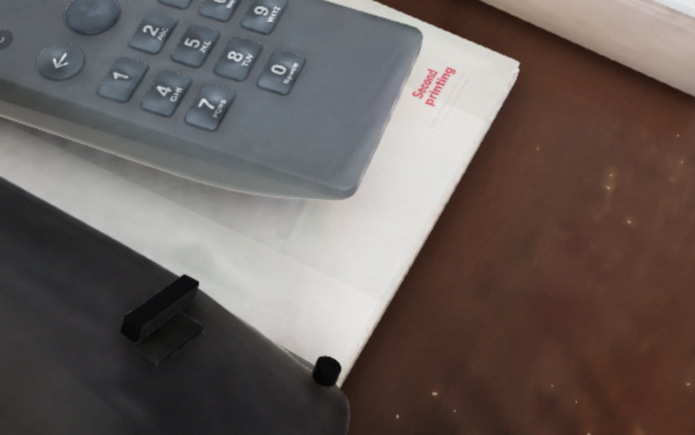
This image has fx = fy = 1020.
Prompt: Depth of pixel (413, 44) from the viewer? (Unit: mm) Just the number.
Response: 207

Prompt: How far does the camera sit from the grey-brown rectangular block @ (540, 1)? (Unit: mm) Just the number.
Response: 263

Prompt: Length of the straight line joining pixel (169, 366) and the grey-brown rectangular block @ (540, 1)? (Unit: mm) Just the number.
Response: 155

